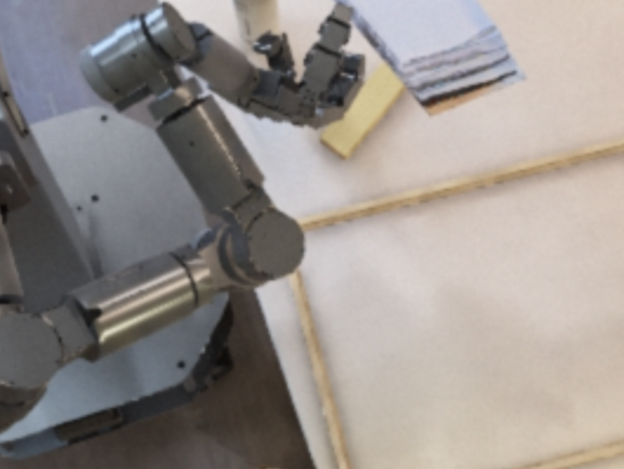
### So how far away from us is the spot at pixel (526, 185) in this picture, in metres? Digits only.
2.25

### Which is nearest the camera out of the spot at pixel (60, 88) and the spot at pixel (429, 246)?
spot at pixel (429, 246)

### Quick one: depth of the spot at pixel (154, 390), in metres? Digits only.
2.70

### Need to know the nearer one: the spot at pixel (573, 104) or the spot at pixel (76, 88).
spot at pixel (573, 104)

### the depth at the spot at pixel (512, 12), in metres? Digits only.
2.32

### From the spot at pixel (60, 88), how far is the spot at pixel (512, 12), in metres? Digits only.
1.25

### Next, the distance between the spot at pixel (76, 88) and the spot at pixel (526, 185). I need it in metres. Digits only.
1.31

